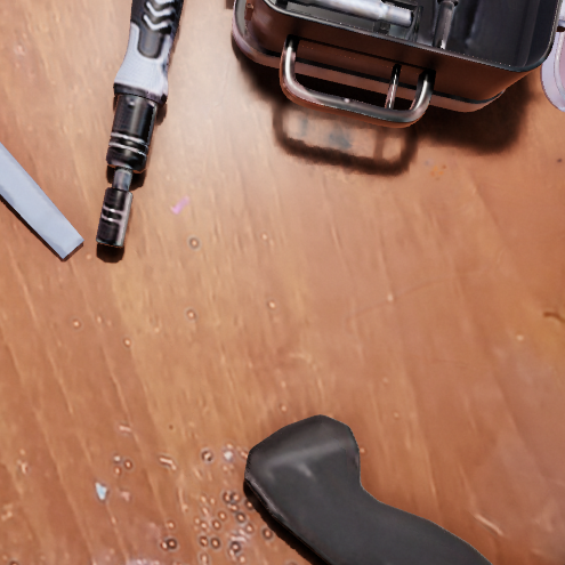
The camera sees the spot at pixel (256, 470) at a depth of 24.3 centimeters.
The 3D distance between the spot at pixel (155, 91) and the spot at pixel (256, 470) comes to 11.9 centimeters.
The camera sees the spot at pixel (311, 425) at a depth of 24.8 centimeters.
